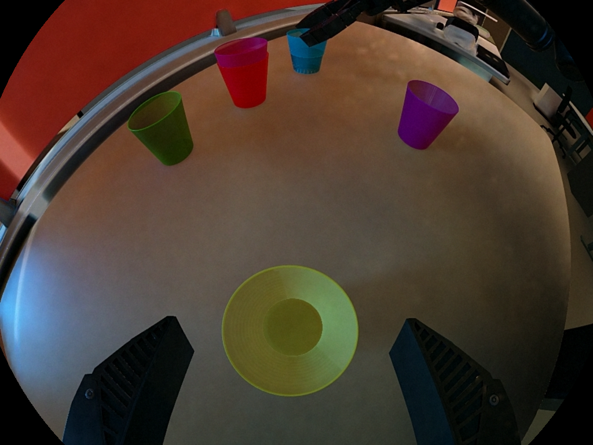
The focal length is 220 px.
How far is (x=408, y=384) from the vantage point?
6.5 cm

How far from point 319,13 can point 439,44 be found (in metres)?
1.036

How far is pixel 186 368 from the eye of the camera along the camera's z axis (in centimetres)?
7.8

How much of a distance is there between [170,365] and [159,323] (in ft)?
0.060

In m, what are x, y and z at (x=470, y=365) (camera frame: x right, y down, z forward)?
(0.064, 0.053, 0.051)

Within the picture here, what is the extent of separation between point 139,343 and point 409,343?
0.108m

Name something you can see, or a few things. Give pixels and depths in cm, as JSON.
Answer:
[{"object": "yellow plastic cup", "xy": [297, 316], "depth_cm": 18.6}, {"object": "green plastic cup", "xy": [157, 113], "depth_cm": 24.0}, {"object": "pink plastic cup", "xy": [257, 46], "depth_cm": 26.1}, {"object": "purple plastic cup", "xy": [417, 132], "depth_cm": 24.8}, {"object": "red plastic cup", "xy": [248, 95], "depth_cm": 28.9}]

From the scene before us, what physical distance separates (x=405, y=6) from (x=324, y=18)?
0.158 metres

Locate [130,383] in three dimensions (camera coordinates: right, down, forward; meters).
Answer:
(-0.057, 0.055, 0.046)

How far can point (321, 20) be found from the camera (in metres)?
0.300

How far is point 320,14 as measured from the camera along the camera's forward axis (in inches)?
11.35

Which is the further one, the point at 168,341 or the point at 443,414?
the point at 168,341

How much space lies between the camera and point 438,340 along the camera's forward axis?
0.212 feet

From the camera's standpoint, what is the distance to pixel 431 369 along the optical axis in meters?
0.054

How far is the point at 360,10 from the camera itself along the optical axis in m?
0.227

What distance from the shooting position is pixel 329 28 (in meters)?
0.245

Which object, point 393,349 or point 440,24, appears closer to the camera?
point 393,349

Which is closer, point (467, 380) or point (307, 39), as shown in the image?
point (467, 380)
